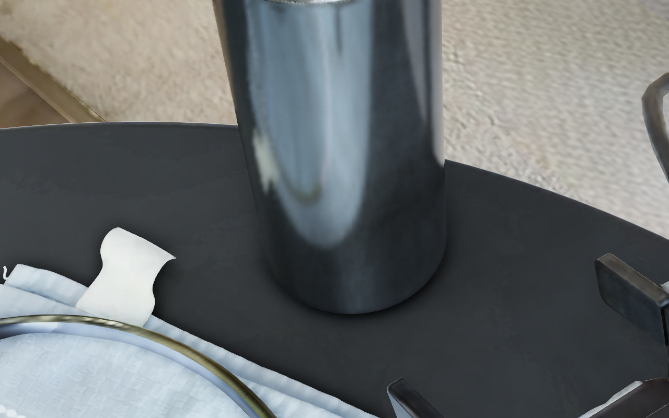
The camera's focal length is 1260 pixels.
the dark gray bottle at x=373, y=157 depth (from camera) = 485mm
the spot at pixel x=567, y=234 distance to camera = 588mm
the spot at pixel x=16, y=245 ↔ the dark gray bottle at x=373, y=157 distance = 213mm
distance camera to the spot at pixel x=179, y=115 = 1667mm
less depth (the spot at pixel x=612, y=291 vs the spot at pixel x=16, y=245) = the spot at pixel x=612, y=291
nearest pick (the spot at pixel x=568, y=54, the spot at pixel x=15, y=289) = the spot at pixel x=15, y=289
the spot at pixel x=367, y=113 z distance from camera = 465mm
